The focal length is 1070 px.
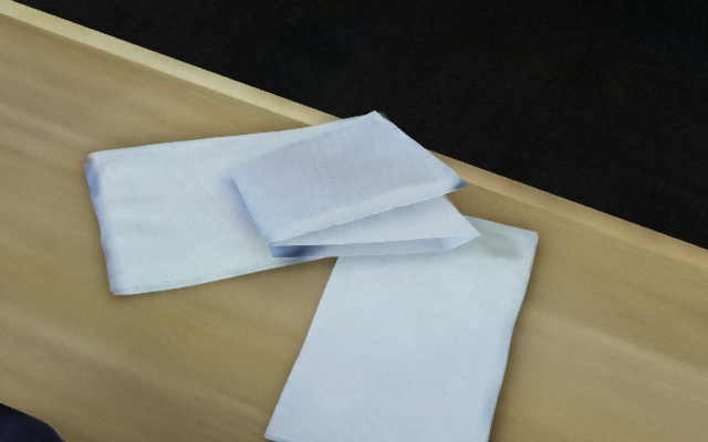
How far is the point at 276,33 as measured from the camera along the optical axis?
203.7 cm

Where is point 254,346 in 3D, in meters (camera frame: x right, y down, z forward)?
(-0.054, 0.069, 0.586)

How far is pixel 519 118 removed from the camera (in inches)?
76.00

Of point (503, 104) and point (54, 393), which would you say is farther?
point (503, 104)

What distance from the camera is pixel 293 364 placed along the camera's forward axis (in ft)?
1.91

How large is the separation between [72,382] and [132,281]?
0.231 ft

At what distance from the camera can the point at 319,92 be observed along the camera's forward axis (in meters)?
1.93

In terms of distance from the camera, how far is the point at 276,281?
2.038 ft

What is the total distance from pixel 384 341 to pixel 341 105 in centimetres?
134.4

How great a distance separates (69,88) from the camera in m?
0.72

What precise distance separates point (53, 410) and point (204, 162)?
19.4 cm

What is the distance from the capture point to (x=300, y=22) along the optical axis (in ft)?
6.79

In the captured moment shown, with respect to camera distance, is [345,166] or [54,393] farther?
[345,166]

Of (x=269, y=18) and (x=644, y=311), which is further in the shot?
(x=269, y=18)

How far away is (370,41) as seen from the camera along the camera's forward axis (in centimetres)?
205.1

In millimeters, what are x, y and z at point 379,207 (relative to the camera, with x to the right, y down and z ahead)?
(15, -8, 600)

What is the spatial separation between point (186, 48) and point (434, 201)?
4.676 feet

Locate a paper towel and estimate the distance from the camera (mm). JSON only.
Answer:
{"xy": [311, 195], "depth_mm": 630}
